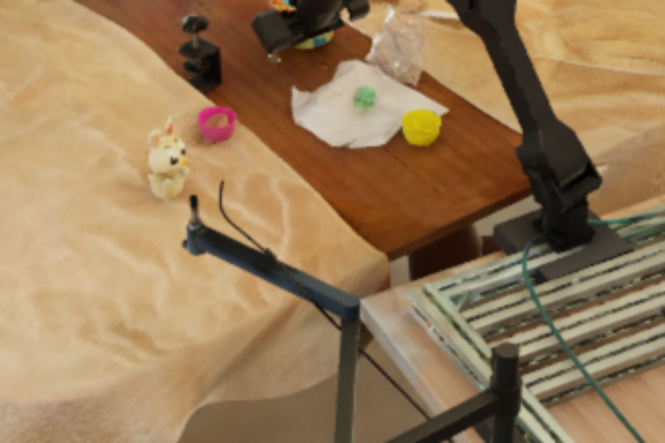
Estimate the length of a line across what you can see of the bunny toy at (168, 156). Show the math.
Actual span ≈ 5.5 cm
Edge pixels: (148, 156), (187, 156)
Span in pixels = 187 - 148 = 39 px
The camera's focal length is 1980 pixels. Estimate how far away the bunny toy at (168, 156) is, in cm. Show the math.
Distance = focal length * actual span / span in pixels = 1980 * 5.5 / 39 = 279.2 cm
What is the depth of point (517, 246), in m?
2.768
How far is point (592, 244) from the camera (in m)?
2.764
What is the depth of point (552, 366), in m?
2.564
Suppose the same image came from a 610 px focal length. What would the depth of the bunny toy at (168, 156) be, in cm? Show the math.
Distance = focal length * actual span / span in pixels = 610 * 5.5 / 39 = 86.0 cm
